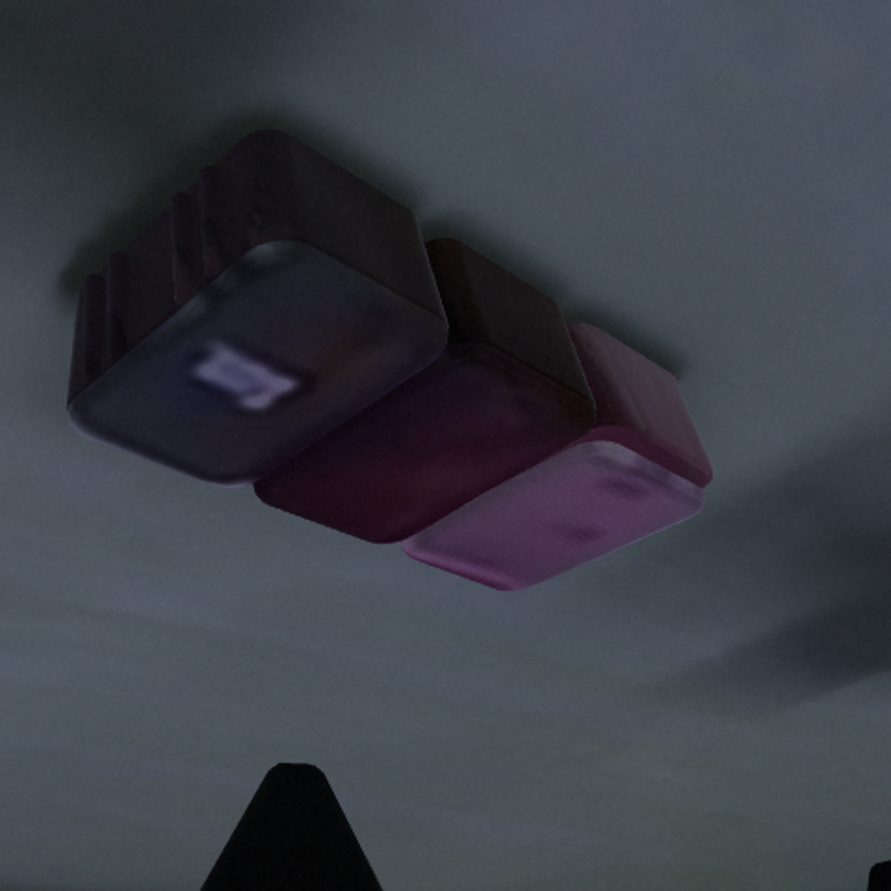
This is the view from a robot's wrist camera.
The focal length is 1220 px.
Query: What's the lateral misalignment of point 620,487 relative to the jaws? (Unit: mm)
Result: right: 42 millimetres
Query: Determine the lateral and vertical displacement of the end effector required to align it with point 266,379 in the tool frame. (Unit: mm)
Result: left: 4 millimetres, up: 27 millimetres
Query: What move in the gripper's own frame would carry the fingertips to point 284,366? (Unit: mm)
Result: left: 2 millimetres, up: 29 millimetres, forward: 40 millimetres
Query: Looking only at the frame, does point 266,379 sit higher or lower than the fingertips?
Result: higher
